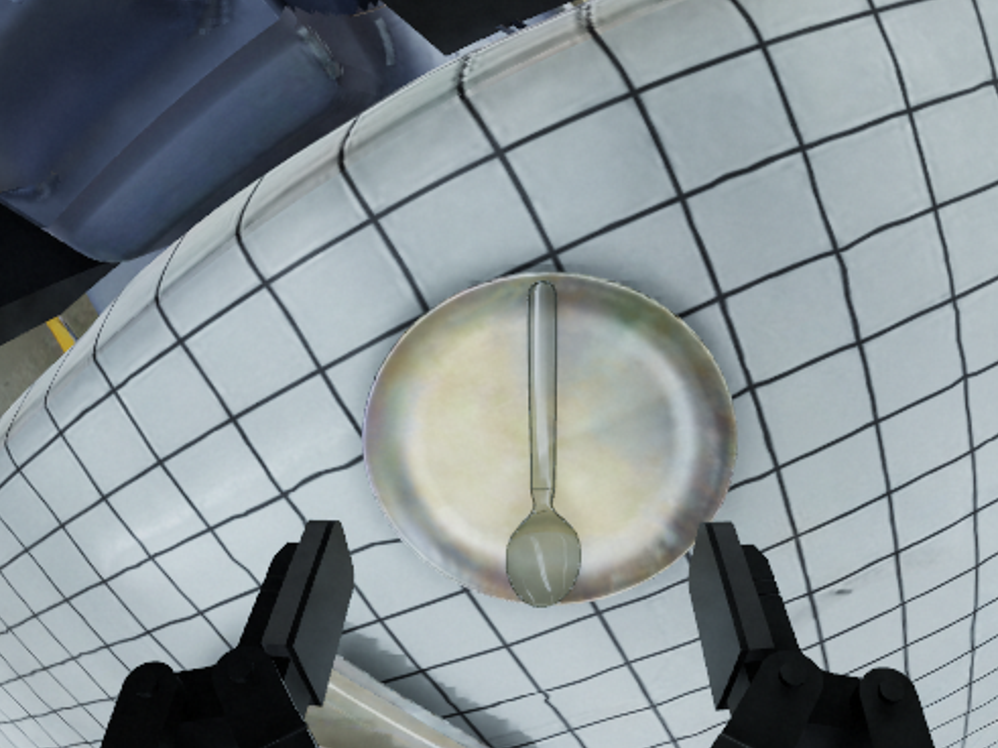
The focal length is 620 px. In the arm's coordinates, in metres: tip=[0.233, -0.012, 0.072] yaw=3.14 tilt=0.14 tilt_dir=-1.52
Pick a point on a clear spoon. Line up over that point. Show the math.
Clear spoon: at (533, 566)
Going straight down, the gripper lands at: (527, 394)
Error right in the picture ≈ 0.002 m
Error up in the picture ≈ -0.072 m
Picture right, in the arm's axes = (cos(yaw), sin(yaw)) = (cos(3.14), sin(3.14)) = (-1.000, 0.002)
Picture up, in the arm's axes = (-sin(yaw), cos(yaw)) = (-0.002, -1.000)
Move = error right · picture right + error up · picture up = 0.002 · (-1.000, 0.002) + (-0.072) · (-0.002, -1.000) = (-0.002, 0.072) m
Target = tip + move = (0.233, -0.012) + (-0.002, 0.072) = (0.231, 0.060) m
Distance to move = √((-0.002)² + 0.072²) = 0.072 m
Lined up to begin with (within 0.02 m)? 0.072 ≥ 0.02, so no
